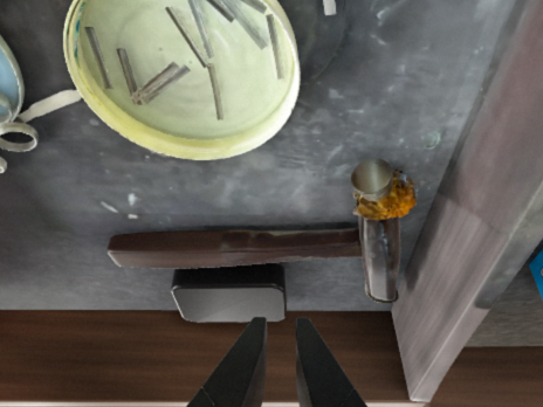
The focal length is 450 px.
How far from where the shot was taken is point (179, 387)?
0.39 metres

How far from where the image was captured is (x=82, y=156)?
0.28m

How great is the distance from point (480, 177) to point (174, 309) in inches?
12.19

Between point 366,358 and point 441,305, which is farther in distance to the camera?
point 366,358

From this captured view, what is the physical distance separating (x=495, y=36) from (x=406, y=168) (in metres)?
0.09

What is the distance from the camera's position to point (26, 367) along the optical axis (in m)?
0.41

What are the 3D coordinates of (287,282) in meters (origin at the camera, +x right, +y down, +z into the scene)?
(0.014, 0.069, 0.390)

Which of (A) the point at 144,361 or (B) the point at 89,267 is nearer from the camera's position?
(B) the point at 89,267

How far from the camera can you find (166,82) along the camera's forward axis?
0.23m

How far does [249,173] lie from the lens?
285mm

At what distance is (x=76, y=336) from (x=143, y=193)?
0.20 metres

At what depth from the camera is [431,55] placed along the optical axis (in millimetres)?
216

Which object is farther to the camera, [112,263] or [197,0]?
[112,263]

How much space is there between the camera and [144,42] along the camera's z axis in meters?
0.21

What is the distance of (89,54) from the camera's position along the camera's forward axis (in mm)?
220

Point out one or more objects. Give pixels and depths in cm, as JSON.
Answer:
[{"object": "silver strip", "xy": [219, 110], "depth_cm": 24.2}, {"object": "metal strip", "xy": [143, 89], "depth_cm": 23.3}, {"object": "round shallow container", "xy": [196, 132], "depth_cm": 25.6}]

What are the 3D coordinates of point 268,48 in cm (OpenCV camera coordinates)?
(-0.1, -7.4, 21.3)

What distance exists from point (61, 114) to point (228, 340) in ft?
0.83
